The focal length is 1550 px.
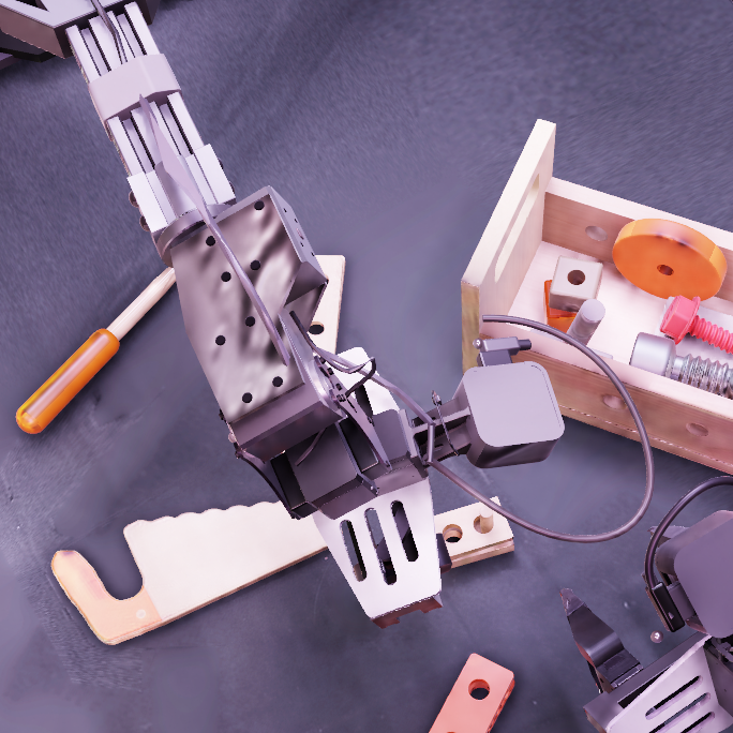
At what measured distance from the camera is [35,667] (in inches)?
37.41

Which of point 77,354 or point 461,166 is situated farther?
point 461,166

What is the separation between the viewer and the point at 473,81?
1.134 metres

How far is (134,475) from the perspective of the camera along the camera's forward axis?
1.006 metres

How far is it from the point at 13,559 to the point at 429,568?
1.034 ft

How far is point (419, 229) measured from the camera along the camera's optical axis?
1078mm

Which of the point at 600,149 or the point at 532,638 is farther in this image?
the point at 600,149

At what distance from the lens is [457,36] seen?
1155 millimetres

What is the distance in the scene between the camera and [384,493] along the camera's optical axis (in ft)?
2.706

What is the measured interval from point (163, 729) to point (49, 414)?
224 mm

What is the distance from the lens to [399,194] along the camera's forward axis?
43.04 inches

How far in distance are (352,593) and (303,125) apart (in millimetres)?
359

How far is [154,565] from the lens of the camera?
0.967m

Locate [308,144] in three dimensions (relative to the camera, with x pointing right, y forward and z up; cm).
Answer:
(-4.2, 112.0, 16.0)

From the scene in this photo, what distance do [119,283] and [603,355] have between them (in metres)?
0.339

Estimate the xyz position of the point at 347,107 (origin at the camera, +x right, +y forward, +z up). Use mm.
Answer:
(-14, 1132, 188)

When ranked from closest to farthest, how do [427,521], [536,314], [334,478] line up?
[334,478]
[427,521]
[536,314]

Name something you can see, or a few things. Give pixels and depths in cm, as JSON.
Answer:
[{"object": "light grey-beige cube nut", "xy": [578, 285], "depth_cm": 97.7}, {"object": "red-orange strip", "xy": [451, 720], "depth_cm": 90.3}, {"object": "orange handled screwdriver", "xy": [43, 415], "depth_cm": 101.3}, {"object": "orange wheel", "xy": [659, 243], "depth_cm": 96.9}, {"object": "wooden toy saw", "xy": [185, 564], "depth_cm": 96.6}]
